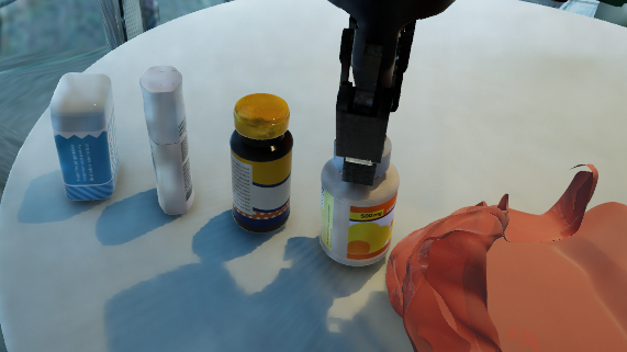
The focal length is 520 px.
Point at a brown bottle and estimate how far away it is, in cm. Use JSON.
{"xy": [254, 211], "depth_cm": 39.9}
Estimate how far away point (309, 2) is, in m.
0.84
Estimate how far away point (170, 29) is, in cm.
72.8
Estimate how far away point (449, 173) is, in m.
0.49
